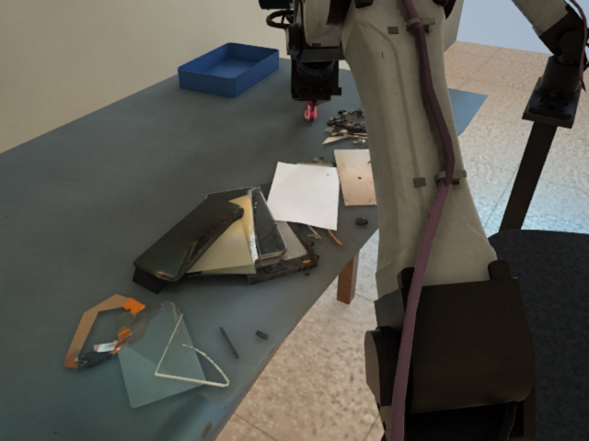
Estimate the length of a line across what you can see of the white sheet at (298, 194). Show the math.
Actual span ~ 9.0 cm
Endpoints: (269, 192), (338, 197)
Apparent span = sqrt((338 - 269)**2 + (197 - 192)**2) = 69 px
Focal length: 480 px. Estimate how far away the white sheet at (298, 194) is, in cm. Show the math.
Depth = focal length * actual span / apparent span = 480 * 9.0 / 69 = 62.6 cm
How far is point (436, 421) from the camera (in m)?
0.277
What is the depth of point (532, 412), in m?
0.269
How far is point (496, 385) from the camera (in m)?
0.252
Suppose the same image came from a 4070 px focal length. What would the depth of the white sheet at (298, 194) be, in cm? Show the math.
Depth = focal length * actual span / apparent span = 4070 * 9.0 / 69 = 530.9 cm
